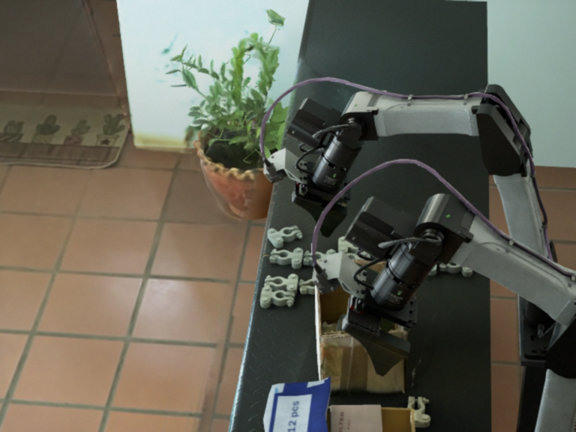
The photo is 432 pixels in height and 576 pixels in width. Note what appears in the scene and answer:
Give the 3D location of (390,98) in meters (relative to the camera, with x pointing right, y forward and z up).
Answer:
(0.171, 2.397, 0.196)

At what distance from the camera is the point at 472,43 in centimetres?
335.5

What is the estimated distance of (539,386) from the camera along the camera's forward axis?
2.64m

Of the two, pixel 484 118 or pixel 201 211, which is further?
pixel 201 211

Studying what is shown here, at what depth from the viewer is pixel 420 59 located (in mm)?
3302

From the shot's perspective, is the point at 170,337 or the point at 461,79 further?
the point at 170,337

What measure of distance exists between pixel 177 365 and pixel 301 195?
1542 millimetres

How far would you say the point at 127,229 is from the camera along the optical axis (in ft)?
14.49

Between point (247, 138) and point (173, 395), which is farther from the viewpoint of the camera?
point (247, 138)

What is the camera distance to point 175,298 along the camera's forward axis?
4.15 metres

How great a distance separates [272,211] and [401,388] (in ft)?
1.85

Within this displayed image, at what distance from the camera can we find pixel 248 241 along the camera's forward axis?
4.36 m

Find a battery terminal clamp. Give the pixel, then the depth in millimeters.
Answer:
(269, 298), 2623 millimeters

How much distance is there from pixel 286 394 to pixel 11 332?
216.3 centimetres

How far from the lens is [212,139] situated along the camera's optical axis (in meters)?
4.28

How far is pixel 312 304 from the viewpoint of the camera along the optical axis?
2631 mm

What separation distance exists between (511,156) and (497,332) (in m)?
1.77

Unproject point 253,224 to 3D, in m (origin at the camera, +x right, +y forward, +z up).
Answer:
(-0.105, 4.428, -0.027)
